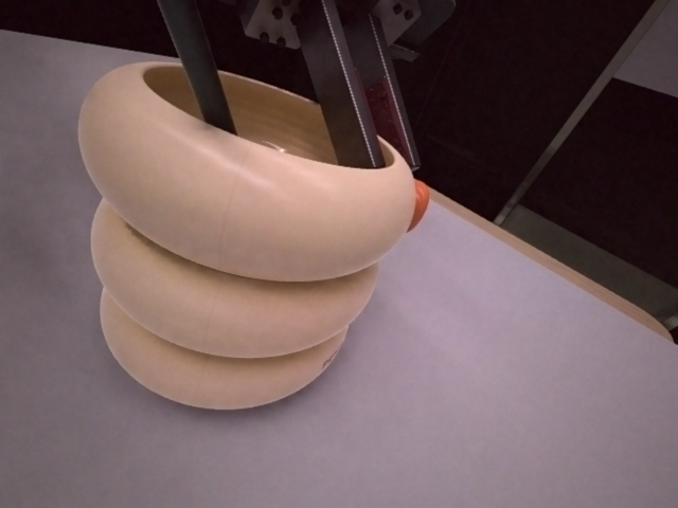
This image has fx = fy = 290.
Operator: What's the distance between the thin dark rod at (199, 52) and the cream stacked ring pot at (228, 321)?
a. 2.3 inches
b. 3.3 inches
Robot: a.
Operator: What's the distance between the point at (171, 66) and the point at (382, 442)?
a. 3.2 inches
b. 1.7 inches
c. 6.2 inches
d. 0.9 inches
Robot: c.
Operator: What's the distance between the point at (366, 312) and the point at (328, 431)?
a. 2.8 inches
b. 4.5 inches
c. 1.8 inches
Robot: a.
Operator: What's the distance between the point at (311, 152) and the point at (305, 295)?
a. 3.6 inches
b. 1.6 inches
c. 0.7 inches
d. 0.3 inches
Robot: a.
Operator: closer one? the thin dark rod at (199, 52) / the point at (222, 334)
a. the point at (222, 334)
b. the thin dark rod at (199, 52)
Robot: b.
Operator: which of the cream stacked ring pot at (228, 321) and the point at (311, 152) does the camera see from farther away
a. the cream stacked ring pot at (228, 321)
b. the point at (311, 152)
Robot: b.
